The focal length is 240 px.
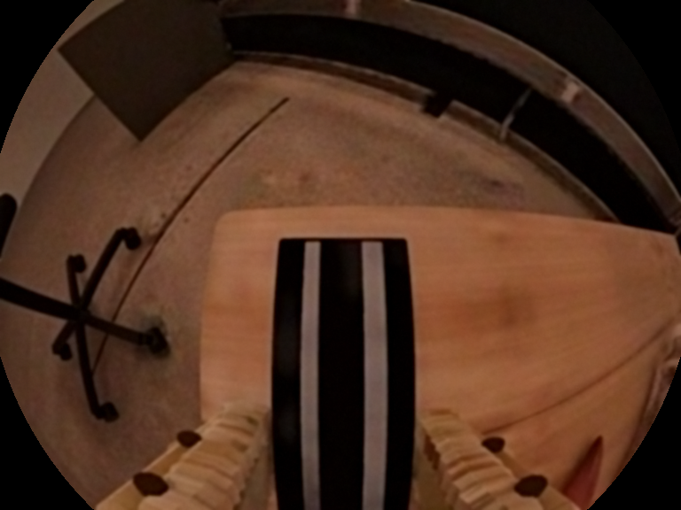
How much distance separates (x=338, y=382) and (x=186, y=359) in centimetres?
64.3

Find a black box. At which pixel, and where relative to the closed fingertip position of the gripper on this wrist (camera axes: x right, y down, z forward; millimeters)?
(359,435), offset (6, -9, -16)

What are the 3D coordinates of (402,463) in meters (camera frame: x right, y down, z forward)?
(0.024, 0.081, 0.068)

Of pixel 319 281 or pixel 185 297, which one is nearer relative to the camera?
pixel 319 281

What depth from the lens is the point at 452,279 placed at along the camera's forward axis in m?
0.132

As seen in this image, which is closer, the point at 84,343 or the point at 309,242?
the point at 309,242

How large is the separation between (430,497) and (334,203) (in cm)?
67.2

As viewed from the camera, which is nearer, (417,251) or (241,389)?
(241,389)

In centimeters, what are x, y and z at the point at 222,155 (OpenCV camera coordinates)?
(-42.7, -35.9, 76.1)

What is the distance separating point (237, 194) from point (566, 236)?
0.770m

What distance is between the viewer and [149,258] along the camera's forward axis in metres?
0.624

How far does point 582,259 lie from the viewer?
0.135m

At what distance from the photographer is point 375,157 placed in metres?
0.739

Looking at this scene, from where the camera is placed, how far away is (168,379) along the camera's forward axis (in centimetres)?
49.6

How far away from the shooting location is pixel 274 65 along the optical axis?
3.313 feet

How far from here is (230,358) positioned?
117mm

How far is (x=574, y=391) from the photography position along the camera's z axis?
99 millimetres

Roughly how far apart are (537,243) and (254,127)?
0.951 m
